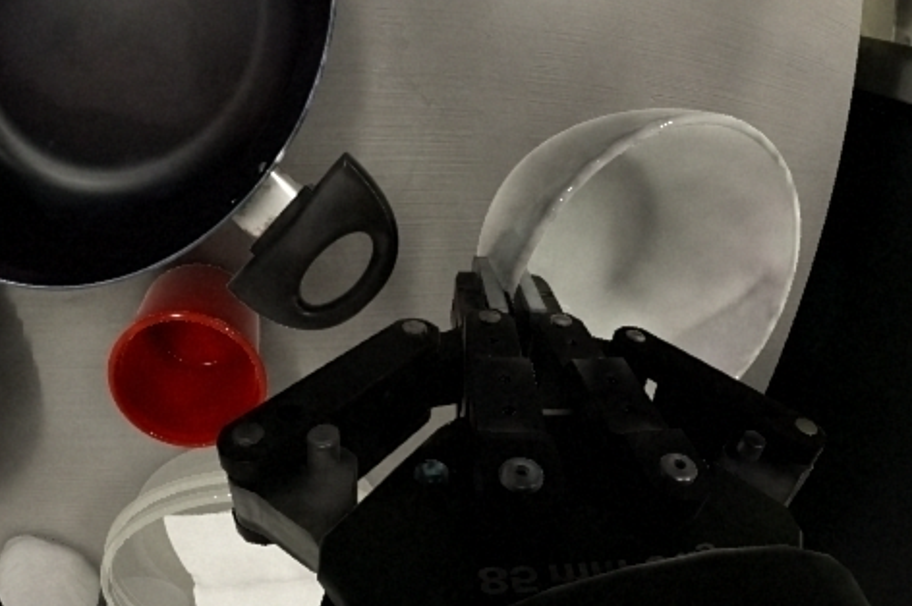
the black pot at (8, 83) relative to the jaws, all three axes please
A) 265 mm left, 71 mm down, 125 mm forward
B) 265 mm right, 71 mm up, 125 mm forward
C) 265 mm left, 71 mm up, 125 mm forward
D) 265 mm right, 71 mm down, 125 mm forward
C
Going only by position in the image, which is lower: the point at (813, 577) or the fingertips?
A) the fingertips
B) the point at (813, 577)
B
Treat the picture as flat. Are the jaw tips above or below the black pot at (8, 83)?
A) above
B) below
B
